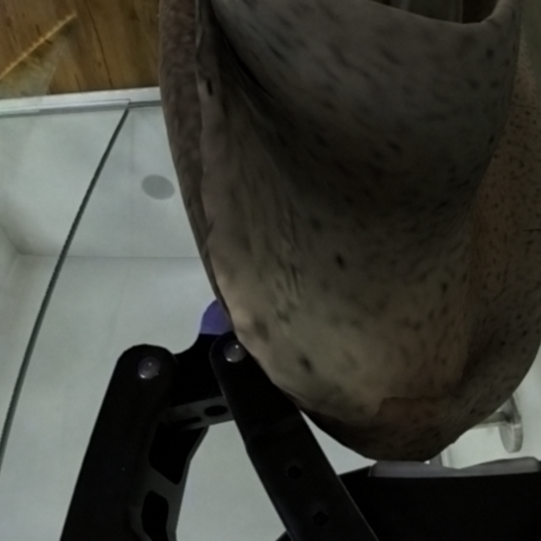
Measured from the camera, the farther of point (538, 77) and the brown towel located at (437, 166) is point (538, 77).
The distance between the lens and point (536, 335) is 6.7 inches.
From the lens, point (321, 221) is about 3.5 inches away.
Between point (382, 120) and point (530, 352), the nearer to the camera turns out to be point (382, 120).
Between point (382, 120) and the brown towel located at (437, 166), the distance is 0.6 inches.
